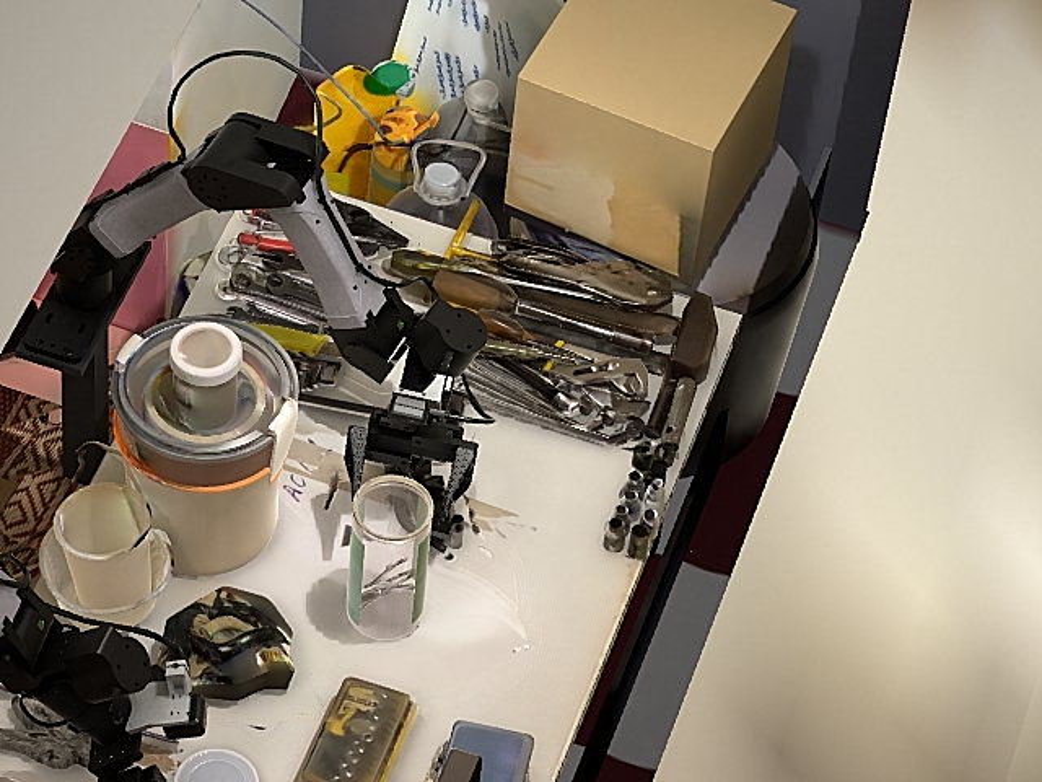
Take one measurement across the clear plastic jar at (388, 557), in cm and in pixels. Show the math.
Real size ≈ 8.2 cm
Edges: (350, 555), (428, 560)
Size in pixels = √((428 - 350)² + (560 - 555)²) = 78 px
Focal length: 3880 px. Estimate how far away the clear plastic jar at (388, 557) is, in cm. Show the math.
Depth = focal length · real size / size in pixels = 3880 · 8.2 / 78 = 407.9 cm
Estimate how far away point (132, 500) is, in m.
4.114
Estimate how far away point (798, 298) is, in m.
4.609
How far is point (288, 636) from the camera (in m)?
4.125
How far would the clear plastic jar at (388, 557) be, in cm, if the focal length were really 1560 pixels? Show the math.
Depth = focal length · real size / size in pixels = 1560 · 8.2 / 78 = 164.0 cm
